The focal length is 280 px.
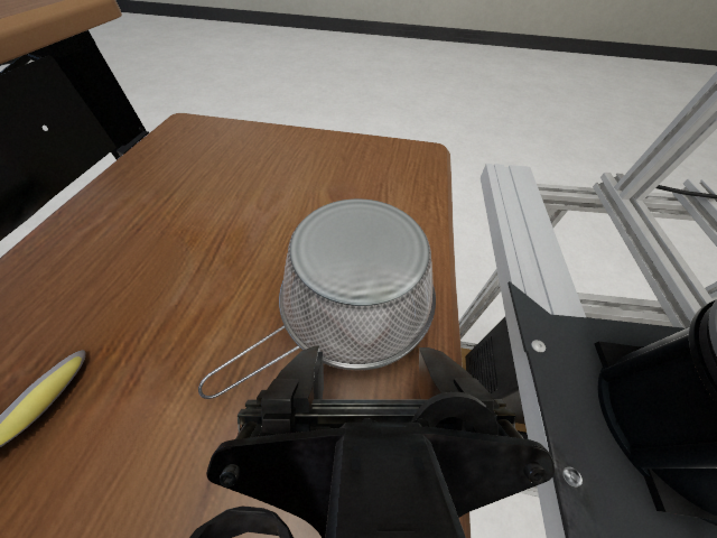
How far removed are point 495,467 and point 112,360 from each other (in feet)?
0.812

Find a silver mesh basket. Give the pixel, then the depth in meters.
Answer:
(378, 308), 0.140 meters

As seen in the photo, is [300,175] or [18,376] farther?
[300,175]

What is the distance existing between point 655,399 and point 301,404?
0.560ft

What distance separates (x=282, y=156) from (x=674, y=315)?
0.414 meters

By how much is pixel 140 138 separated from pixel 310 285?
39.5cm

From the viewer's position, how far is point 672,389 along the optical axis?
13.0 centimetres

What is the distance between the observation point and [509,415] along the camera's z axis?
0.336ft

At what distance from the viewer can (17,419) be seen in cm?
16.4

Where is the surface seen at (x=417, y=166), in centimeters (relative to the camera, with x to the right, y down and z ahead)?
(7.5, -13.0, 35.5)

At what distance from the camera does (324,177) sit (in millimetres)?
335

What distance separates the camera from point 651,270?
0.245 metres

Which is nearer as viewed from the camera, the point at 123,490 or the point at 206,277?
the point at 123,490

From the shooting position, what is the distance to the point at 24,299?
0.745 feet

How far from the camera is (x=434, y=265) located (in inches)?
10.29

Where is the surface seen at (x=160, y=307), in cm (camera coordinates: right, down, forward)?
(-16.0, 3.1, 22.7)

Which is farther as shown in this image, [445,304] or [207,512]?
[445,304]

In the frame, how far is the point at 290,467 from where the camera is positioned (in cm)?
8.4
